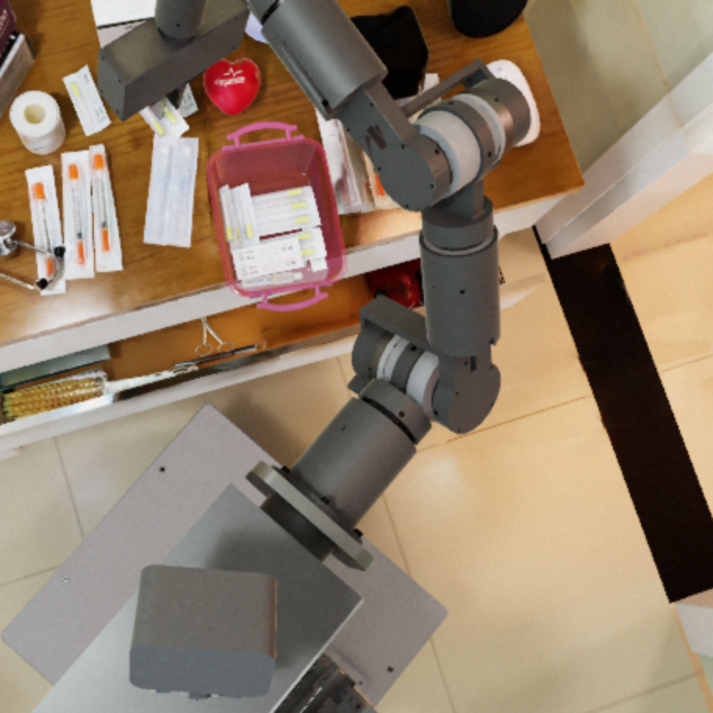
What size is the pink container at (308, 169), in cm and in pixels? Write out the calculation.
Physical size: about 22.6 cm
Edge pixels: (257, 122), (294, 309)
Size in the image = sqrt((294 - 257)^2 + (309 - 122)^2) = 191 px
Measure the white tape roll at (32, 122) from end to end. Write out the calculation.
Physical size: about 7.8 cm
Edge pixels: (23, 92), (53, 151)
Size in the image = sqrt((53 - 23)^2 + (151 - 92)^2) = 66 px
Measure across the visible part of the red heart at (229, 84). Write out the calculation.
Physical size: about 7.0 cm
Edge pixels: (212, 102), (253, 61)
Size in the image = sqrt((253 - 212)^2 + (102 - 61)^2) = 58 px
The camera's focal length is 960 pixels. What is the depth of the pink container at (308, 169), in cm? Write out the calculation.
Distance = focal length * physical size / size in the image = 960 * 22.6 / 191 = 113.6 cm
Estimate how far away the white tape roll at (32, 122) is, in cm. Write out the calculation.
Distance = focal length * physical size / size in the image = 960 * 7.8 / 66 = 113.5 cm
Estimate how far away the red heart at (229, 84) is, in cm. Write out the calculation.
Distance = focal length * physical size / size in the image = 960 * 7.0 / 58 = 115.9 cm
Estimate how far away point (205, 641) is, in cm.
70.5
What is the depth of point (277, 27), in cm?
79.2
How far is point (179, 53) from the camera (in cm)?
93.9
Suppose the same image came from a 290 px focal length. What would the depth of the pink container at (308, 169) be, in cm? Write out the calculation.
Distance = focal length * physical size / size in the image = 290 * 22.6 / 191 = 34.3 cm
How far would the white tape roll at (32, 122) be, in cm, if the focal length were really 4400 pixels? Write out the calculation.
Distance = focal length * physical size / size in the image = 4400 * 7.8 / 66 = 520.0 cm
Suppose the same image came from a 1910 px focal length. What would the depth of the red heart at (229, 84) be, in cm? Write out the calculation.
Distance = focal length * physical size / size in the image = 1910 * 7.0 / 58 = 230.5 cm
